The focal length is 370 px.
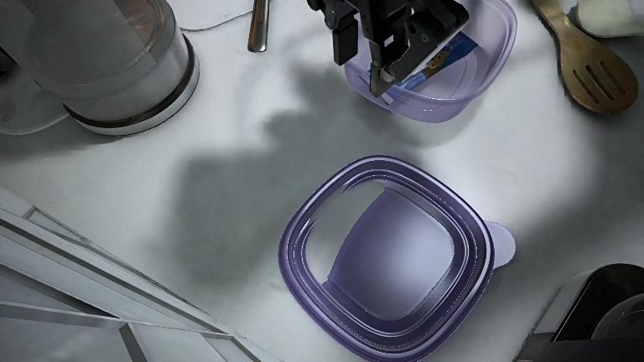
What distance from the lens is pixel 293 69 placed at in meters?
0.435

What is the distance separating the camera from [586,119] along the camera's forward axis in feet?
1.259

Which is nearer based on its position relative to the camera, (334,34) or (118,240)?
(334,34)

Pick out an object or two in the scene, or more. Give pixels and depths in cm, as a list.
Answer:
- wooden spoon [579, 47]: 40.9 cm
- grey metallic utensil [262, 7]: 46.6 cm
- purple lid [433, 265]: 32.8 cm

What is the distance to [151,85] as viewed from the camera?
374 millimetres

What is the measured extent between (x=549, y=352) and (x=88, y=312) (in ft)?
0.885

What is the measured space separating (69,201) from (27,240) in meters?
0.203

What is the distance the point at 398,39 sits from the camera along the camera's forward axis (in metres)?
0.264

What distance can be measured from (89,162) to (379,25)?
335 mm

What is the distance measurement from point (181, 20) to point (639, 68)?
0.537 m

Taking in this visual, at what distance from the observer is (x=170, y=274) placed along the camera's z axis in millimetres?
343

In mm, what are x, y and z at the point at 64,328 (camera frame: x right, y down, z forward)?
(-75, 43, 110)

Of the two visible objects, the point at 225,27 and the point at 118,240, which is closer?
the point at 118,240

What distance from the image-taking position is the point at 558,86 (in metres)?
0.403

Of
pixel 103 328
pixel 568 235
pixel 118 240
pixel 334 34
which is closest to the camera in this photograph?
pixel 103 328

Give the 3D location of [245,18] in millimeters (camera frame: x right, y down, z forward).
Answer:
(-98, -207, 475)

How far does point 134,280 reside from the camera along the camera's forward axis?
0.269m

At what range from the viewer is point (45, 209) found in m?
0.378
